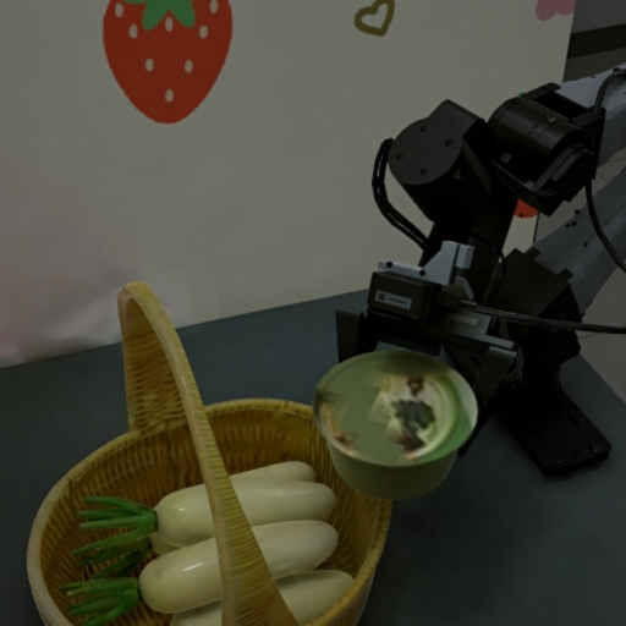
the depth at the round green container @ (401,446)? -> 70.2 cm.
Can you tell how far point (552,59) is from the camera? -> 109.4 cm.
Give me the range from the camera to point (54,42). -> 89.3 cm.
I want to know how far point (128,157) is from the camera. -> 98.1 cm.
